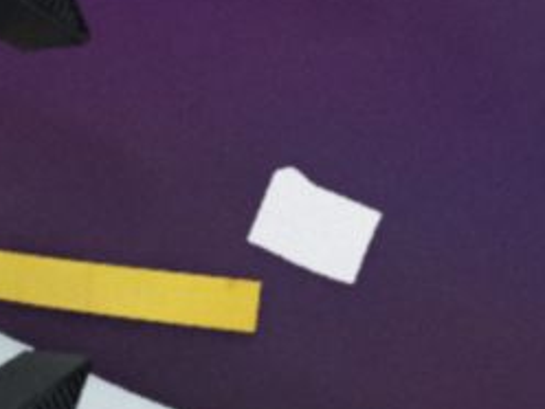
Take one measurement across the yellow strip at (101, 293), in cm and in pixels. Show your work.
True size ≈ 2.6 cm
Edge pixels: (99, 314), (105, 263)
Apparent size = √((105 − 99)² + (314 − 263)²) = 51 px
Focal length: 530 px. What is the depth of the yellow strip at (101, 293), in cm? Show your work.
Distance = focal length × true size ÷ apparent size = 530 × 2.6 ÷ 51 = 27.0 cm
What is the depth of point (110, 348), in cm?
25.6
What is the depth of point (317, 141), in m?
0.266
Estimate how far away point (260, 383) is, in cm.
26.3
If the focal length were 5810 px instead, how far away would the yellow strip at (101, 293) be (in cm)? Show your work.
Distance = focal length × true size ÷ apparent size = 5810 × 2.6 ÷ 51 = 296.2 cm
